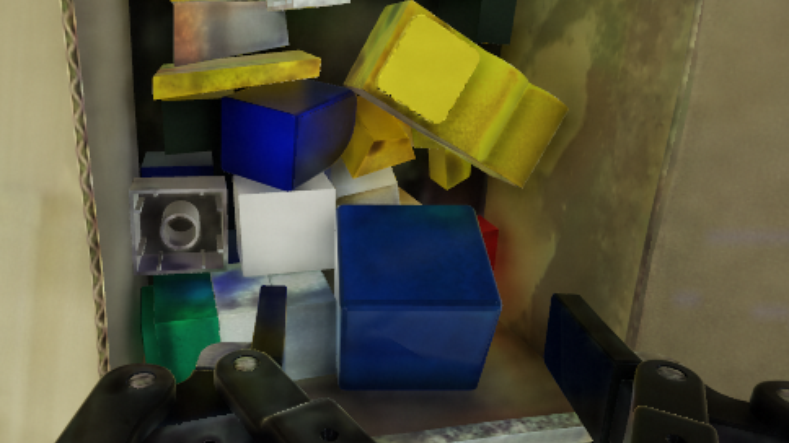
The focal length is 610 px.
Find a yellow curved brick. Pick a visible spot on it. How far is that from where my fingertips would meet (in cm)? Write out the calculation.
Where the fingertips would meet: pixel (414, 308), depth ≈ 17.1 cm
Yellow curved brick: pixel (416, 52), depth ≈ 19.0 cm
Forward = object depth - fingertip depth = 19.0 - 17.1 = 1.9 cm
Right of the fingertips ≈ 0.4 cm
Down from the fingertips ≈ -7.7 cm
Total distance = √(forward² + right² + down²) = √(1.9² + 0.4² + (-7.7)²) = 7.9 cm
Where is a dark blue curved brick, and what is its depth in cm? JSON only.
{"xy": [279, 124], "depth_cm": 19.8}
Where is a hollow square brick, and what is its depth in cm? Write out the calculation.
Position in the image: (162, 228)
Opposite edges: (130, 227), (226, 223)
Size in the image = √((226 - 130)² + (227 - 223)²) = 96 px
Actual size ≈ 3.3 cm
Distance = focal length · actual size / size in the image = 610 · 3.3 / 96 = 21.0 cm
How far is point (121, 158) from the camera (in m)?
0.19
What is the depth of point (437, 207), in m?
0.21
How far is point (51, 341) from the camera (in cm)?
26.5
